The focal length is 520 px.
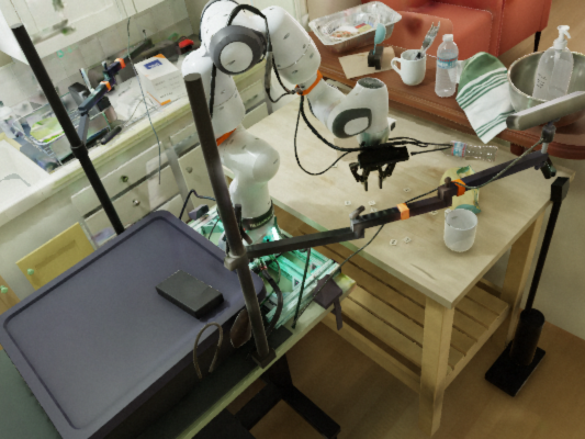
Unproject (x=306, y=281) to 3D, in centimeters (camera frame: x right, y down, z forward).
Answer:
(4.0, 17.6, 147.1)

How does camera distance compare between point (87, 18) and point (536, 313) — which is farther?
point (87, 18)

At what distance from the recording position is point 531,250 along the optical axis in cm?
183.6

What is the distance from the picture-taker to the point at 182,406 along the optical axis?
1.262 meters

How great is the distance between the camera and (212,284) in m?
1.313

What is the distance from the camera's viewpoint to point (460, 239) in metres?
1.386

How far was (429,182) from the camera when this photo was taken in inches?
65.40

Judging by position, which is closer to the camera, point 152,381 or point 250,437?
point 152,381

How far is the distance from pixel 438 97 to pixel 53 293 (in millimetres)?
1327

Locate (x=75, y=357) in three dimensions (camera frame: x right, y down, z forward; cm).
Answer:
(-51.3, 32.5, 120.4)

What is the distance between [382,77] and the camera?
187.3 centimetres

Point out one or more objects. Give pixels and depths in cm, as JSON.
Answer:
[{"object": "power brick", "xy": [183, 289], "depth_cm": 126.9}]

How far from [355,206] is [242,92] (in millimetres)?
1201

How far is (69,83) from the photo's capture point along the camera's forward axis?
246.5 cm

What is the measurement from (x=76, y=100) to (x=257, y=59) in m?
1.449

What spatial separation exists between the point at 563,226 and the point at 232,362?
1.360 m

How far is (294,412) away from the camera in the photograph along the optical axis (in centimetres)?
213.8

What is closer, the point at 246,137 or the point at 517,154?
the point at 246,137
